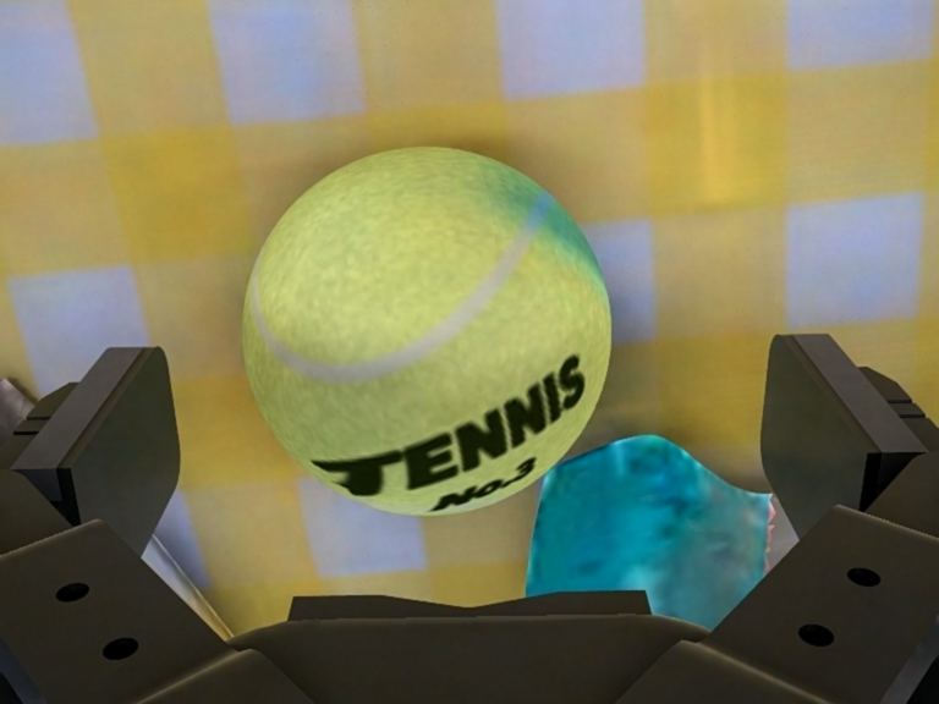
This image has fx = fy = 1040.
How far to the left or right of where the gripper is pointing is point (95, 159)?
[A] right by 0.075 m
[B] left by 0.075 m
=> B
Left or right of the gripper: point (580, 109)?
[A] right
[B] left
=> A
If the end effector travels 0.09 m straight along where it's pointed, does it stop short of point (95, 159)?
[A] Yes
[B] No
=> B
To get the tool pointing straight at point (887, 216), which way do I go and by how much?
[A] right by 0.087 m, up by 0.007 m
[B] left by 0.087 m, up by 0.007 m
=> A
How much should the hand move up or down, in its own frame, to line up with point (95, 159)?
=> up by 0.019 m
vertical distance from gripper axis to point (580, 109) (end-effector frame)?
[A] down by 0.028 m
[B] up by 0.028 m
=> B
